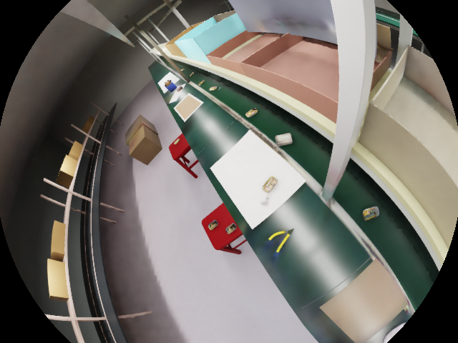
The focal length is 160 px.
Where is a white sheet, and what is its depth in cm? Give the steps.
Position in the image: (260, 161)
Edge pixels: (231, 199), (278, 155)
Size in pixels = sqrt((278 - 231)^2 + (199 - 155)^2) = 64 px
Real size: about 34.7 cm
Depth = focal length * real size / size in pixels = 160 * 34.7 / 64 = 86.8 cm
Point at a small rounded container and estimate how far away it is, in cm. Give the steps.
Position in the image: (266, 186)
Edge pixels: (264, 191), (275, 178)
Size in pixels = sqrt((275 - 264)^2 + (191 - 178)^2) = 17 px
Real size: about 8.7 cm
Depth = focal length * real size / size in pixels = 160 * 8.7 / 17 = 81.9 cm
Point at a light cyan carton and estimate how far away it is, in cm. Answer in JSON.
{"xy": [205, 41], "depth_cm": 60.8}
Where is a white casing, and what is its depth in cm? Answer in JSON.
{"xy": [283, 141], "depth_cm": 82.7}
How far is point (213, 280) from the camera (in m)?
1.41
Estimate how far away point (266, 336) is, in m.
0.91
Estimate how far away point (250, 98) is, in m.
1.12
